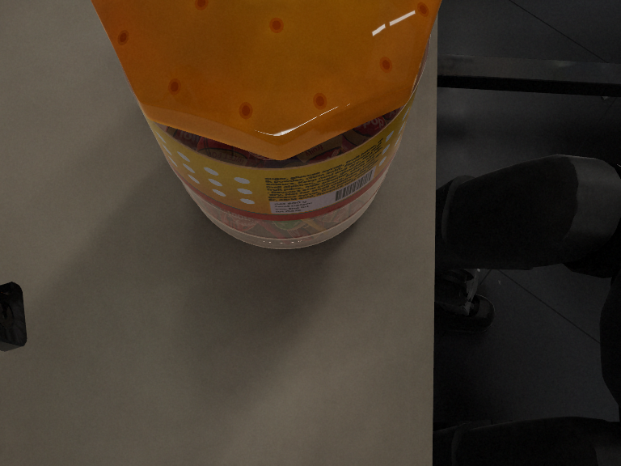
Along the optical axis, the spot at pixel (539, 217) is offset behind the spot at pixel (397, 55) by 31.7 centimetres.
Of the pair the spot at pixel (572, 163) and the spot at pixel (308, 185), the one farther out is the spot at pixel (572, 163).
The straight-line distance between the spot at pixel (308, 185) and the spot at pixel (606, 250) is 35.2 centimetres.
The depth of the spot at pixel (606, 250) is 57.6 centimetres.
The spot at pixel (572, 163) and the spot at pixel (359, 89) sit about 36.8 centimetres from each other.
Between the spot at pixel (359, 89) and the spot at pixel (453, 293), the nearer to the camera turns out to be the spot at pixel (359, 89).
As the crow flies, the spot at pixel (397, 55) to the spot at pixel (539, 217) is 36.0 centimetres.
